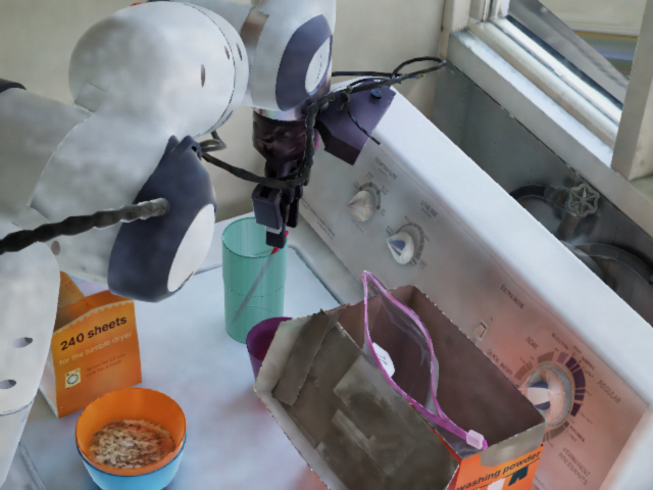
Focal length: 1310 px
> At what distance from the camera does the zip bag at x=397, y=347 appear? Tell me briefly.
The depth is 1.37 metres.
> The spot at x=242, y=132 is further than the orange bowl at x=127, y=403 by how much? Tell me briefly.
Approximately 0.35 metres.
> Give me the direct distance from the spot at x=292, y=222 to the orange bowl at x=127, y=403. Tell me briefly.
It comes to 0.28 metres.
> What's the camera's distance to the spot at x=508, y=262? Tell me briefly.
Its depth is about 1.47 metres.
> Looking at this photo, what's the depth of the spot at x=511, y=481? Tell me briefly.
That's 1.26 metres.
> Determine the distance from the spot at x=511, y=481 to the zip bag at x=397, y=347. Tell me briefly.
Best guess: 0.19 metres.
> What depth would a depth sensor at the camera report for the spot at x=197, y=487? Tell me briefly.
Somewhere near 1.42 metres.
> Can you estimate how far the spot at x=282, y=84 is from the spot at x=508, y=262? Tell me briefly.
They're about 0.38 metres apart.
